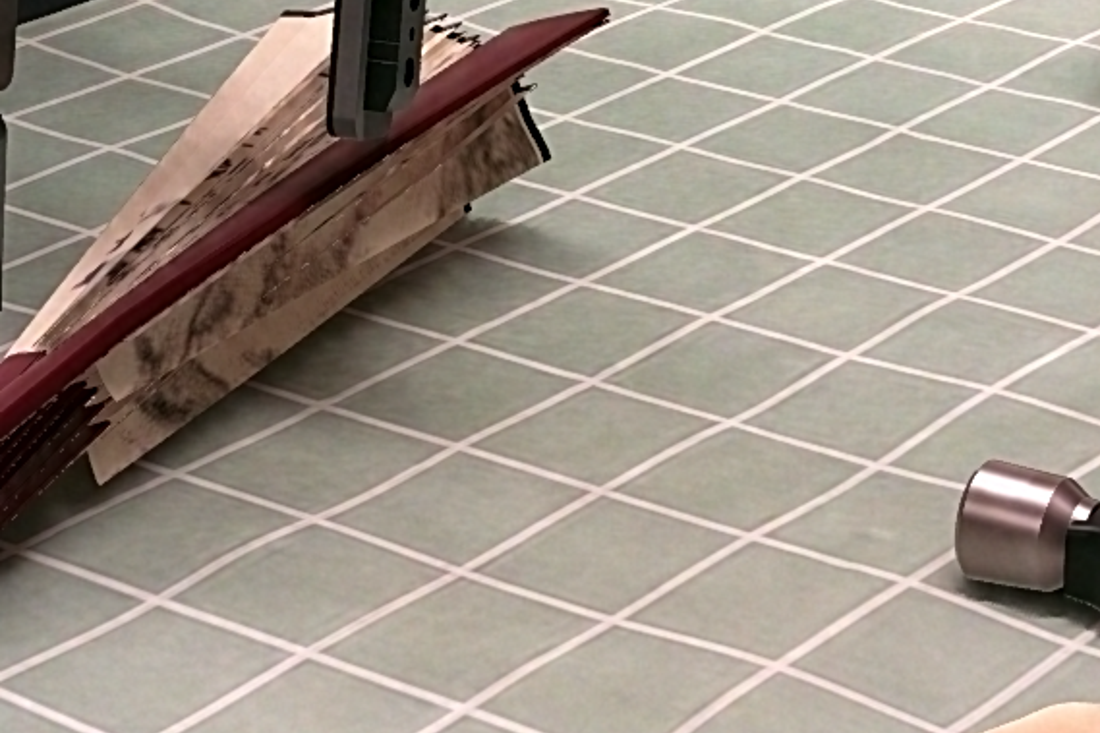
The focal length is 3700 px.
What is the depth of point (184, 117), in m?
0.99
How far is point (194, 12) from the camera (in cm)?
106.8
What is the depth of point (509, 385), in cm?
82.7
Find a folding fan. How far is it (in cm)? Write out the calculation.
Location: (221, 198)
Edges: (195, 118), (336, 312)
Size in the image = sqrt((336 - 195)^2 + (312 - 118)^2) = 240 px
Actual size: about 5.5 cm
Distance from the camera = focal length * actual size / size in the image = 3700 * 5.5 / 240 = 84.8 cm
